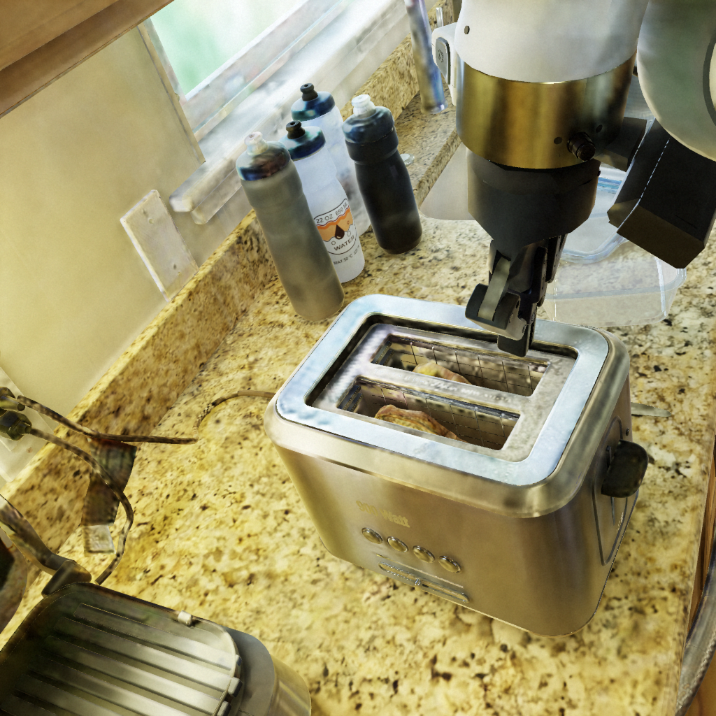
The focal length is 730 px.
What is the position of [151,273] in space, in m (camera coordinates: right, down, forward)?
(-0.262, -0.108, 0.926)

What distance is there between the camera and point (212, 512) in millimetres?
795

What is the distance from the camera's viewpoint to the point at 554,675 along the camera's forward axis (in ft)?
1.86

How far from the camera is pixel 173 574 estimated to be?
74.6cm

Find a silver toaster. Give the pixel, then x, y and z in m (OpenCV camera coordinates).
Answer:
(410,521), at (0.039, 0.122, 0.545)

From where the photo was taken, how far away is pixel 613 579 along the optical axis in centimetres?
61.2

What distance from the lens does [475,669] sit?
58.8 cm

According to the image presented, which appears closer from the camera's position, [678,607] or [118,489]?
[678,607]

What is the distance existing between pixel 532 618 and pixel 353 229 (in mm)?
613

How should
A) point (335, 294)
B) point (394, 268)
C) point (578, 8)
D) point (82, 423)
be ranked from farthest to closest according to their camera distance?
point (394, 268) → point (335, 294) → point (82, 423) → point (578, 8)

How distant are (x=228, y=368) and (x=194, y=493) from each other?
21.0 centimetres

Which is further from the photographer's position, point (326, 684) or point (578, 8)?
point (326, 684)

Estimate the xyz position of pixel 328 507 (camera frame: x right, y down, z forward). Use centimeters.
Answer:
(-2.4, 12.4, 60.5)

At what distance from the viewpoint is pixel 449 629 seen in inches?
24.39

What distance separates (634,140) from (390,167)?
641 mm

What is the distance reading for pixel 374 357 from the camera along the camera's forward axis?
62.0 cm

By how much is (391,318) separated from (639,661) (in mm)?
336

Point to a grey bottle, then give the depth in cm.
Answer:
(313, 298), 97.0 cm

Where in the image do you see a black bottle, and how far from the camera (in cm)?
[380,162], 97.8 cm

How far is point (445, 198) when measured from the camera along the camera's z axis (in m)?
1.36
